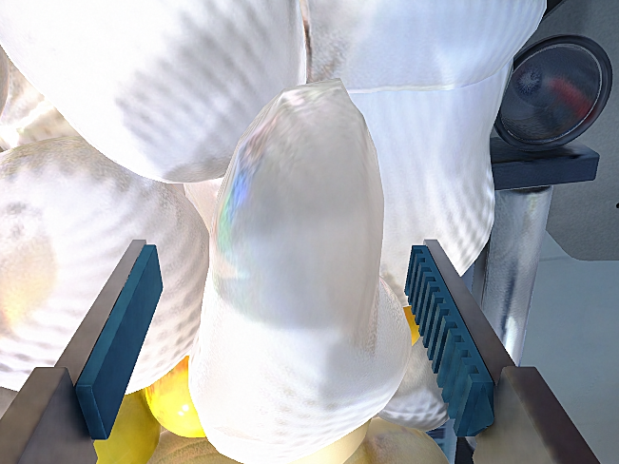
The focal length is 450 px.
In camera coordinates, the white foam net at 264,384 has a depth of 128 mm.
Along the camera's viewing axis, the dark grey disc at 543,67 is 363 mm out.
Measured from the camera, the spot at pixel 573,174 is 350 mm away.
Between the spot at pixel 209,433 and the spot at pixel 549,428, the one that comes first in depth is the spot at pixel 549,428.
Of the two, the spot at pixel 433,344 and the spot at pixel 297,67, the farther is the spot at pixel 297,67.
